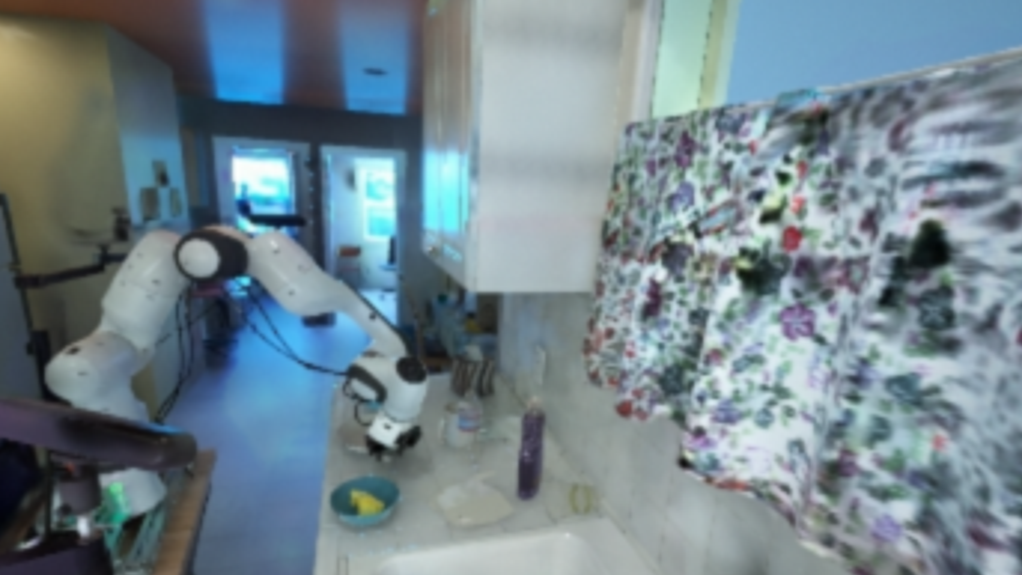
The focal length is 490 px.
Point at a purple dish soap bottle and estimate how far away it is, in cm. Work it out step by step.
Location: (525, 484)
Endpoints: (528, 500), (535, 408)
Size in pixels = sqrt((535 - 528)**2 + (500 - 408)**2) = 92 px
Actual size ~ 21.8 cm
Depth = focal length * actual size / size in pixels = 490 * 21.8 / 92 = 116.1 cm
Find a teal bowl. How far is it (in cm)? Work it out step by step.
Location: (341, 499)
Endpoints: (330, 500), (399, 500)
Size in pixels = 399 - 330 = 69 px
Actual size ~ 14.7 cm
Depth = focal length * actual size / size in pixels = 490 * 14.7 / 69 = 104.4 cm
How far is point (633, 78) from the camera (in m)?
0.934
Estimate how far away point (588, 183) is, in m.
1.049
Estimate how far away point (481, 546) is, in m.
0.984
